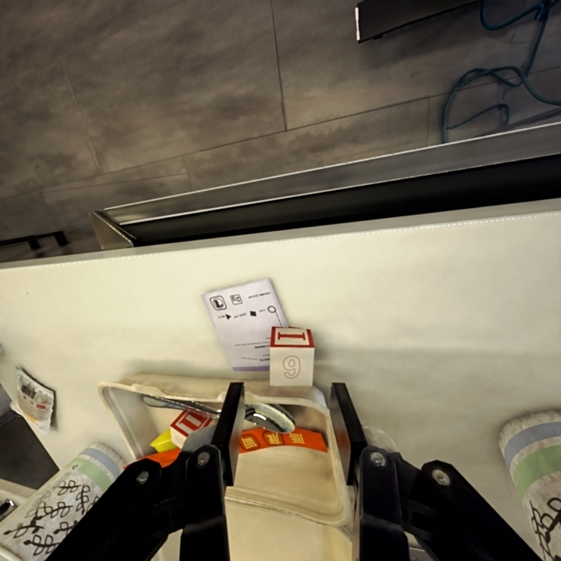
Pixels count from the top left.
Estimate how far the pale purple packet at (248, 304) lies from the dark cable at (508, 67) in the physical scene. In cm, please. Close to 97.2 cm.
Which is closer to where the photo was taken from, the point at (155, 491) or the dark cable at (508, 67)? The point at (155, 491).
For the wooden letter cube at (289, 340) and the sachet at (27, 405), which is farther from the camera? The sachet lies farther out.
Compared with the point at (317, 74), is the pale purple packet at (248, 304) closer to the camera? yes
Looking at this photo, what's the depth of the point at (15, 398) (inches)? Around 13.5 in.
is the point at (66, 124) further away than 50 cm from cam yes
